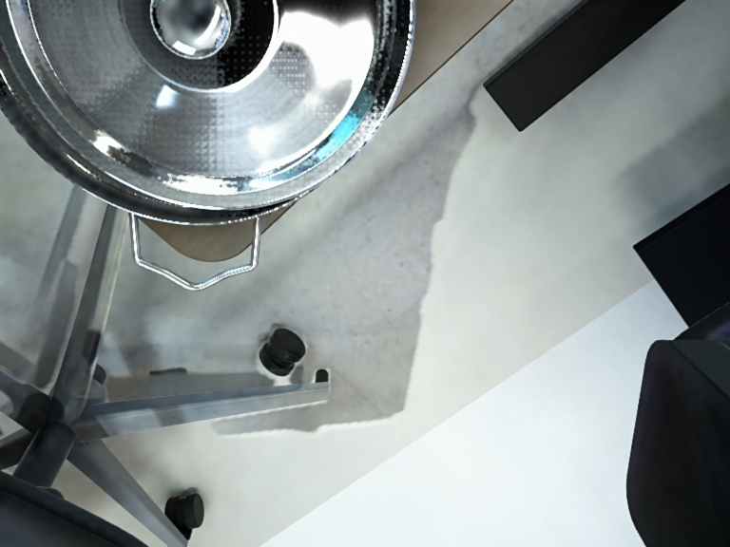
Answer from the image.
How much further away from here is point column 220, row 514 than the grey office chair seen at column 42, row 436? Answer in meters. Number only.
0.379
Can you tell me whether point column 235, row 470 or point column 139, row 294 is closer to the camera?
point column 139, row 294
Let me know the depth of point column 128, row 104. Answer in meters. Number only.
0.161
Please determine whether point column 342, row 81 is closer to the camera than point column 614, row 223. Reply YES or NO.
YES.
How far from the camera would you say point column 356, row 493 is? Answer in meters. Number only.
1.245
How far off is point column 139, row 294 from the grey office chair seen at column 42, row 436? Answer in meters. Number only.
0.251
